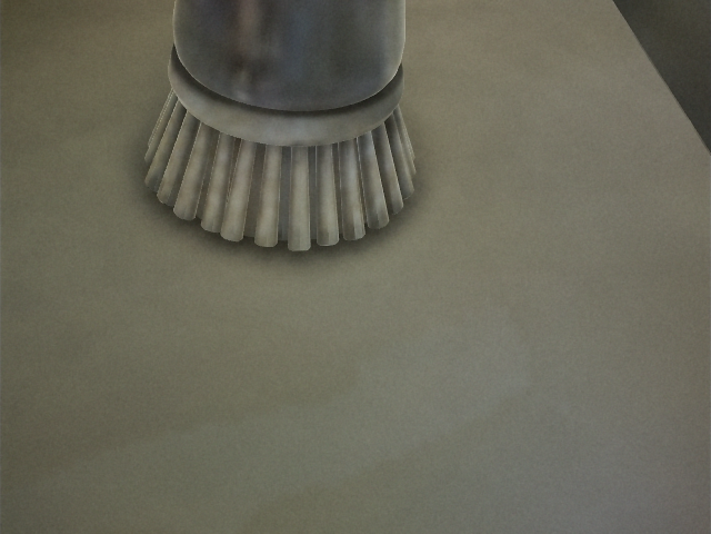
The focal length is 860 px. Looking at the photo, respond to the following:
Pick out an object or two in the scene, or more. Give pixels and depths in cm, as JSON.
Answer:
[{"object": "dish scrub brush", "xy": [320, 81], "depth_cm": 18.0}]

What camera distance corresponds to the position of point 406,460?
15.9 cm

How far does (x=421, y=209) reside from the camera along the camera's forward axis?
21.7 cm

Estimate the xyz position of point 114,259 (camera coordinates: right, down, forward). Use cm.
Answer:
(-5.4, -0.2, 19.2)

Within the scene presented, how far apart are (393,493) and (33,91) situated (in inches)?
6.23

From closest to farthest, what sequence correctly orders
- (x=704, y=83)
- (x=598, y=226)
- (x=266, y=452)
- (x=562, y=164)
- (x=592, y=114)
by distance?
1. (x=266, y=452)
2. (x=598, y=226)
3. (x=562, y=164)
4. (x=592, y=114)
5. (x=704, y=83)

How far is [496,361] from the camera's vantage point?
0.180 meters

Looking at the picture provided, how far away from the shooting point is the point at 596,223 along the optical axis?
22.0cm

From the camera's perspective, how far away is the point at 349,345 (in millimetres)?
179

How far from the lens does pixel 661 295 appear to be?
20.1 cm

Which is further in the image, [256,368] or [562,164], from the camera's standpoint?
[562,164]

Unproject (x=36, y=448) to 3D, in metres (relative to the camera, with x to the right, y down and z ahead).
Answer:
(-0.057, 0.032, 0.152)

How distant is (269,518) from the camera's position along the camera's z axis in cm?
14.7

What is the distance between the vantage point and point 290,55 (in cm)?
17.6

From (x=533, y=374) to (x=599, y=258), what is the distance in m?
0.045

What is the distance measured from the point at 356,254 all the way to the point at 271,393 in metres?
0.047

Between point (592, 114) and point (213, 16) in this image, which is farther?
point (592, 114)
